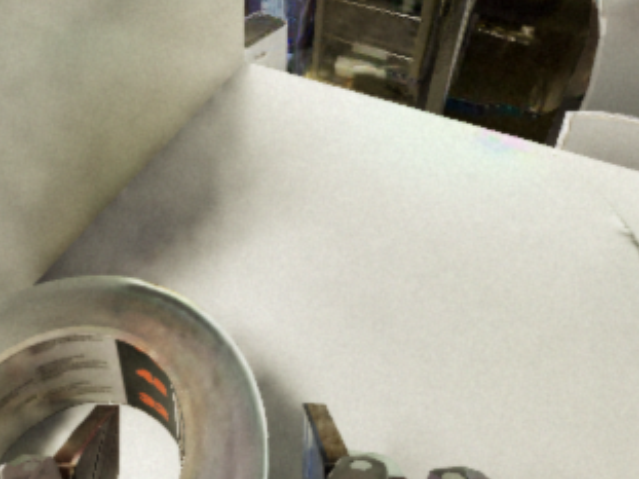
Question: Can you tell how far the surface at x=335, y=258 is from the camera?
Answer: The camera is 31.8 centimeters from the surface at x=335, y=258.

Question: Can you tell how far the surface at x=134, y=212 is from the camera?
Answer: The camera is 32.3 centimeters from the surface at x=134, y=212.

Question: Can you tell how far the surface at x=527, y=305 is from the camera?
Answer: The camera is 31.2 centimeters from the surface at x=527, y=305.

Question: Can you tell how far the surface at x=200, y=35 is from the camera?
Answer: The camera is 35.1 centimeters from the surface at x=200, y=35.

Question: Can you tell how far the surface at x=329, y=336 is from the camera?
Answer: The camera is 28.9 centimeters from the surface at x=329, y=336.

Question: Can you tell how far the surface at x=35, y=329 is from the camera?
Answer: The camera is 21.9 centimeters from the surface at x=35, y=329.

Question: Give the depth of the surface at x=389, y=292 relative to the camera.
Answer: Estimated at 30.7 centimeters.

